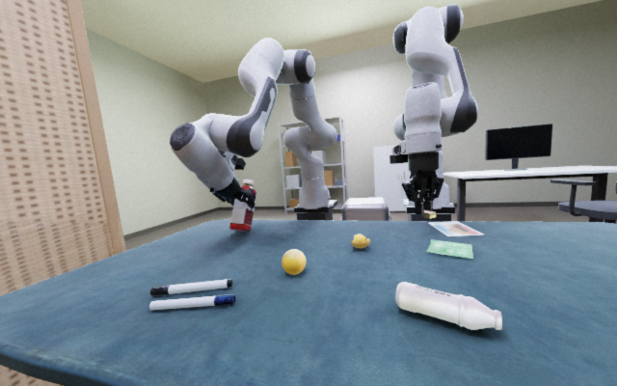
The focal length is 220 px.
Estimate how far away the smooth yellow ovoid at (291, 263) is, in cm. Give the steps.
Physical span ≈ 4.8 cm
Opposite edges: (285, 270), (302, 253)
Span in pixels = √((302 - 285)² + (270 - 253)²) = 24 px
Distance = focal length · physical span / span in pixels = 220 · 4.8 / 24 = 44.0 cm
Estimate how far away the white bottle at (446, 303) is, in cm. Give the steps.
Physical span ≈ 3.4 cm
Opposite edges: (442, 319), (449, 293)
Span in pixels = √((449 - 442)² + (319 - 293)²) = 27 px
Distance = focal length · physical span / span in pixels = 220 · 3.4 / 27 = 27.7 cm
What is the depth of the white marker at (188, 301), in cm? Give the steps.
Physical span ≈ 10.6 cm
Opposite edges: (148, 305), (213, 300)
Span in pixels = √((213 - 148)² + (305 - 300)²) = 65 px
Distance = focal length · physical span / span in pixels = 220 · 10.6 / 65 = 35.9 cm
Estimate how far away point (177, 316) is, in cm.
34.8
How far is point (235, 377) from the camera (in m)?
0.238
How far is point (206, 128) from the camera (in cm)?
55.3
